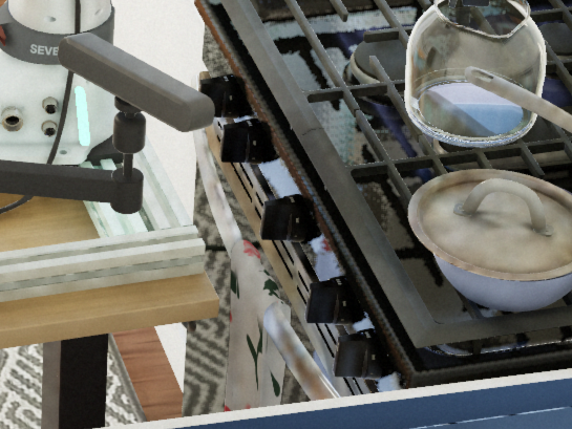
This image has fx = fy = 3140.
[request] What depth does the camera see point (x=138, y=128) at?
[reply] about 2.84 metres
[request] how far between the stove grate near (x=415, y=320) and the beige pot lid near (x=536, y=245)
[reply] about 0.14 metres
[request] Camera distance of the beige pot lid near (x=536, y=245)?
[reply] about 3.12 metres
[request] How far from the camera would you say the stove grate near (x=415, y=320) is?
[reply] about 3.12 metres
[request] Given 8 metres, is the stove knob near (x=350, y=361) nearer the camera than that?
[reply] yes
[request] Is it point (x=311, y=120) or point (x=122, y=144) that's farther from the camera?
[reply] point (x=311, y=120)
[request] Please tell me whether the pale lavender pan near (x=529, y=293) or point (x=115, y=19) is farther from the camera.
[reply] point (x=115, y=19)
